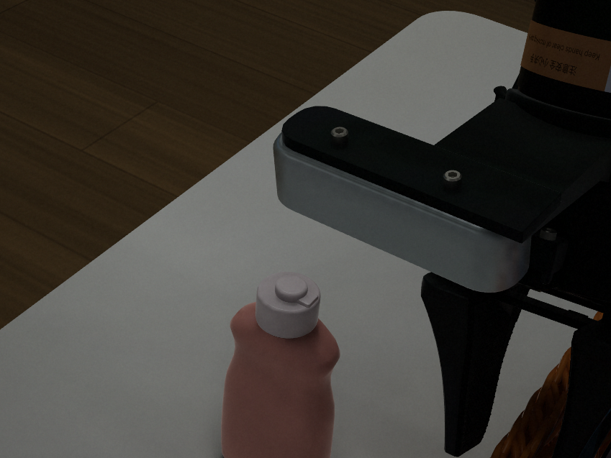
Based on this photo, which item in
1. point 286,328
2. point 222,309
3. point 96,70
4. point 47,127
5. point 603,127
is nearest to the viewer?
point 603,127

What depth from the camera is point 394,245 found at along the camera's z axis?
0.355 meters

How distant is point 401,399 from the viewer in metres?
0.566

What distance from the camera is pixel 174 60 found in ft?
7.464

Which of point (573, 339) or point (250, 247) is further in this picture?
point (250, 247)

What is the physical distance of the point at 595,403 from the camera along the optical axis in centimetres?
39.8

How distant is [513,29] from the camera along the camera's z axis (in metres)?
0.878

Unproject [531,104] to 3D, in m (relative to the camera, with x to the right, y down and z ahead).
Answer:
(0.074, -0.041, 0.382)

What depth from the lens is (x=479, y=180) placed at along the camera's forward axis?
0.342 meters

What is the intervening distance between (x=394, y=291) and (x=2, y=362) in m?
0.209

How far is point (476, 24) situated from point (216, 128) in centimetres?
125.1

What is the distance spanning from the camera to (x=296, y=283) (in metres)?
0.457

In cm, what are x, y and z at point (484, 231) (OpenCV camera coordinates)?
(5.1, 0.1, 33.1)

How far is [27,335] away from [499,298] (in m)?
0.268

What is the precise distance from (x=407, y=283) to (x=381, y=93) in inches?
7.79

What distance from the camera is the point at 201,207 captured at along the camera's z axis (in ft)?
2.213

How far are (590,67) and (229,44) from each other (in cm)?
200.9

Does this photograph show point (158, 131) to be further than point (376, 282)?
Yes

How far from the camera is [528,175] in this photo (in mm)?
343

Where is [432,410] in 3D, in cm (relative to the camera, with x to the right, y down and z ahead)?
(6.2, 8.8, 56.2)

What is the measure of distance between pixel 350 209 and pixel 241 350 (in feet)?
0.448

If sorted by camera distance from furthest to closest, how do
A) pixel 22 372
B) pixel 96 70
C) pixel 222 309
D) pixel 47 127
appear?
1. pixel 96 70
2. pixel 47 127
3. pixel 222 309
4. pixel 22 372

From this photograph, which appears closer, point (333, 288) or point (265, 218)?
point (333, 288)
